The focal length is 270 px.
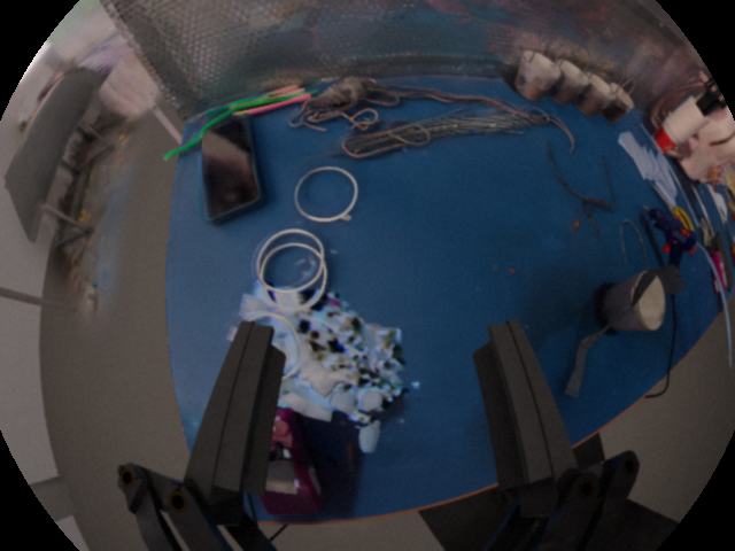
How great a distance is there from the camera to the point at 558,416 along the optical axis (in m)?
0.061

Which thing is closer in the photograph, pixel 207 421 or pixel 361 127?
pixel 207 421

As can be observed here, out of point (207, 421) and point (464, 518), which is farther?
point (464, 518)

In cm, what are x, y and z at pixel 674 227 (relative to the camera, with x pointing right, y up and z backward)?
(48.3, 7.5, -23.0)

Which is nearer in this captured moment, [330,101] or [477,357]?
[477,357]

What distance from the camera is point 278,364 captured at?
9.6cm

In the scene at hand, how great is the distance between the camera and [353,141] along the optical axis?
12.24 inches

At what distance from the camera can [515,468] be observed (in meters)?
0.062

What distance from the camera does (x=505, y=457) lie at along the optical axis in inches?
2.64

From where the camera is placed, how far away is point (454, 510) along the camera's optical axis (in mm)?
495

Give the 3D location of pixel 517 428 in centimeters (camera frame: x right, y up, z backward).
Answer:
(4.3, -4.4, -6.2)

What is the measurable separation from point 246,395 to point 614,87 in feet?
2.420

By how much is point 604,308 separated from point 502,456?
323 mm

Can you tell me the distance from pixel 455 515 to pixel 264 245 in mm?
764

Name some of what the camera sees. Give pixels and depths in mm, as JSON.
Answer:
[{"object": "dark phone", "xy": [234, 181], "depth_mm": 295}, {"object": "basket", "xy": [577, 83], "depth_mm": 287}]

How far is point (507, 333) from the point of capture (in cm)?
8.6

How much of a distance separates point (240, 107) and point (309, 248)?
0.869 feet

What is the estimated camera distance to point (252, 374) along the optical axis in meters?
0.075
